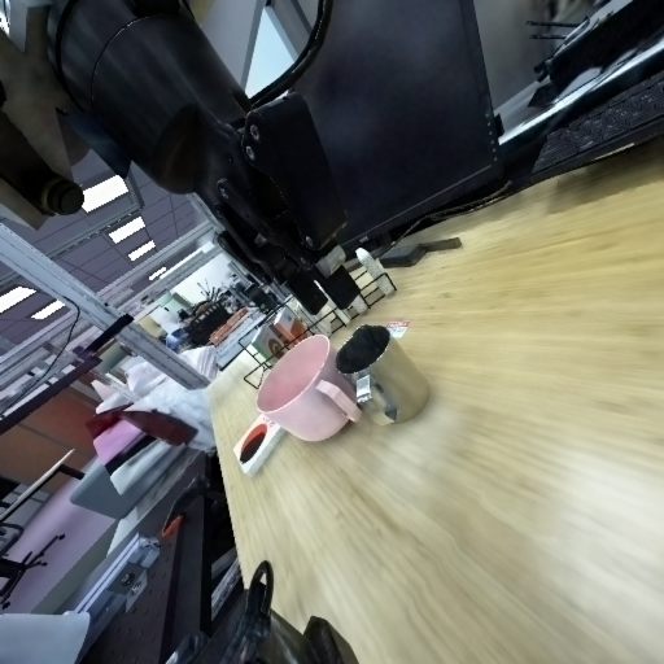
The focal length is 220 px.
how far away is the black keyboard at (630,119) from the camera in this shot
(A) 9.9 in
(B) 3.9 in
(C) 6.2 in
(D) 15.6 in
A

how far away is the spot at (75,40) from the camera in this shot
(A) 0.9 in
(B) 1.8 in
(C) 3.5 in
C

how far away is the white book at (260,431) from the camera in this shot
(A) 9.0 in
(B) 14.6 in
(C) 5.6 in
B

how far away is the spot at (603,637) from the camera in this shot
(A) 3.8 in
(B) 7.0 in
A

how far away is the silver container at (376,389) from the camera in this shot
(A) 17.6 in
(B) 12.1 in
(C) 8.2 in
C

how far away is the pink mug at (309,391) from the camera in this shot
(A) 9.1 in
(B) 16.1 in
A

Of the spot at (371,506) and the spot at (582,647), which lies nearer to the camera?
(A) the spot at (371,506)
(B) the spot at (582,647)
B

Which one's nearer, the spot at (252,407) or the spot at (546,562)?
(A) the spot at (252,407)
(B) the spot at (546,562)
B

